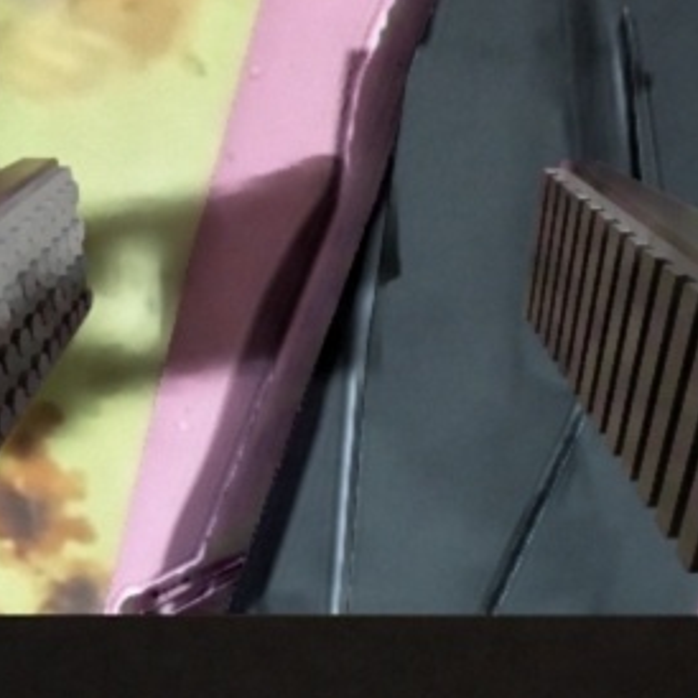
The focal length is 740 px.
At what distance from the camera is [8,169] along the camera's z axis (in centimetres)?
9.0

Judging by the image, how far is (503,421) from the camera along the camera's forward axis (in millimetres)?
162

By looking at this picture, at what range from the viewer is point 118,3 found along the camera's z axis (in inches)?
5.45

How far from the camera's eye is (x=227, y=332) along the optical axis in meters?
0.165

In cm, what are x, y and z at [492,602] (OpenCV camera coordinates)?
(3.2, 5.8, 17.4)

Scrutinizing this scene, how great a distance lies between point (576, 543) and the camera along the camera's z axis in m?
0.172

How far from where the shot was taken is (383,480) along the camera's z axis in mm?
160

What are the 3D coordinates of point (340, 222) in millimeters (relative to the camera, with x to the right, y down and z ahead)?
(-3, -28, 161)

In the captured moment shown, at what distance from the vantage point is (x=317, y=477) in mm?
161

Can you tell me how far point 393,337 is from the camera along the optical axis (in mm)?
151

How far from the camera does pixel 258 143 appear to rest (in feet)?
0.502

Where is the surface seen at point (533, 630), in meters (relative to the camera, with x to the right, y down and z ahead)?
(0.007, 0.010, 0.028)
